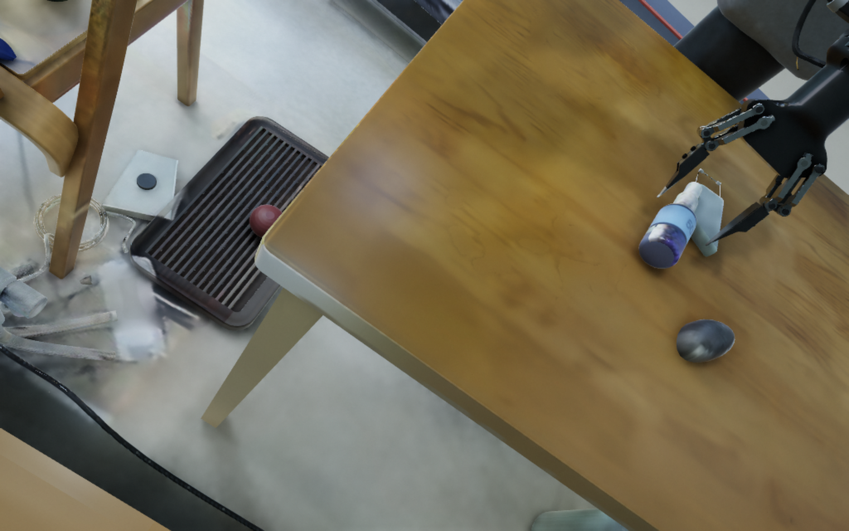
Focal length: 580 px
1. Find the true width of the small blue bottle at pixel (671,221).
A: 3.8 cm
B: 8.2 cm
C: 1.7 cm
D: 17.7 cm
A
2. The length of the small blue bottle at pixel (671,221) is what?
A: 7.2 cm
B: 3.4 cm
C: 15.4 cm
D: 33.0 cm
A
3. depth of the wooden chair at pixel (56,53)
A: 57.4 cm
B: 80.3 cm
B
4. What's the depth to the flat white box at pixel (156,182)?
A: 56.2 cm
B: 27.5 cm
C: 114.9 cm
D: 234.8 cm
C
